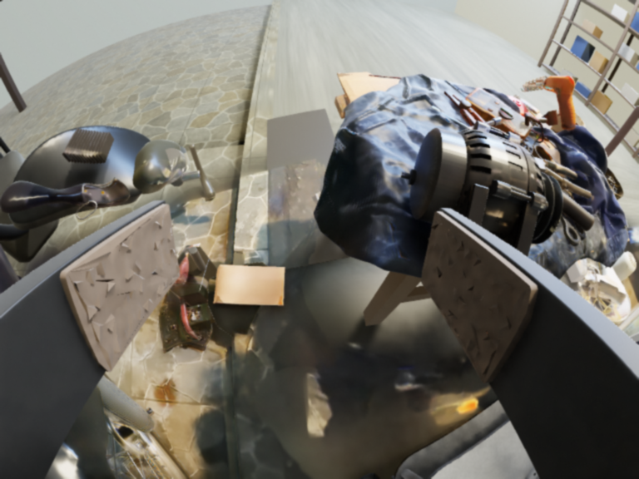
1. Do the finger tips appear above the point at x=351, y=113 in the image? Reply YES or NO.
NO
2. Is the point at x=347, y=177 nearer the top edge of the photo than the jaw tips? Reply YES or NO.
YES
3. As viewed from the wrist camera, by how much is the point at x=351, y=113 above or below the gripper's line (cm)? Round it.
6 cm up
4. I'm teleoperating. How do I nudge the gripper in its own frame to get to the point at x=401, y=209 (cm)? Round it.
12 cm right, 6 cm down and 25 cm forward
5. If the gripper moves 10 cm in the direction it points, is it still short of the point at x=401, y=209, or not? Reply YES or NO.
YES
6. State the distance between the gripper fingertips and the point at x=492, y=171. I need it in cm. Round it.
about 23 cm
